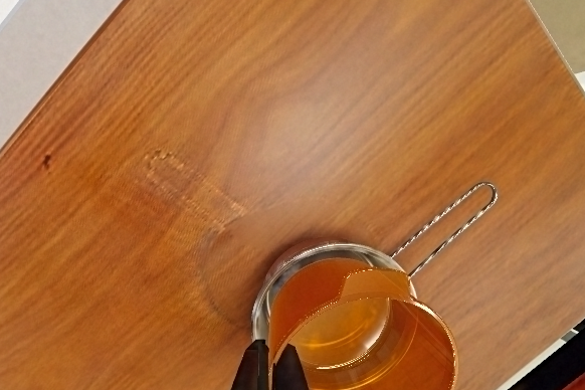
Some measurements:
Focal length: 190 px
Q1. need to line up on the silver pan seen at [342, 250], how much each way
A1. right 48 millimetres and up 33 millimetres

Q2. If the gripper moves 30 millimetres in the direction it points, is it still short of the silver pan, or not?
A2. yes

